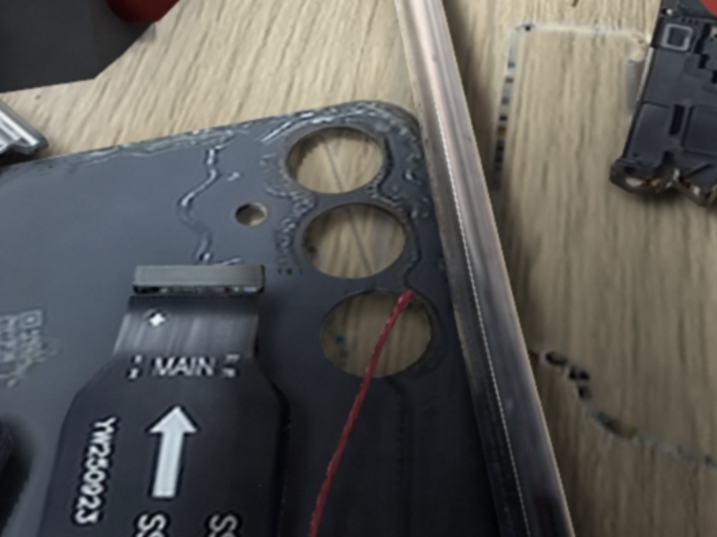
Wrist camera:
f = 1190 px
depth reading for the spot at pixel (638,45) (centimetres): 18.2
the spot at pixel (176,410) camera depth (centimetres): 13.7
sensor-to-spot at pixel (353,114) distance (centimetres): 17.2
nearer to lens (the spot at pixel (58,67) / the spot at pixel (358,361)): spot at pixel (58,67)
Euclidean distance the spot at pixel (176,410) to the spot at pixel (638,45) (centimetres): 9.3
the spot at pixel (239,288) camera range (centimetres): 14.7
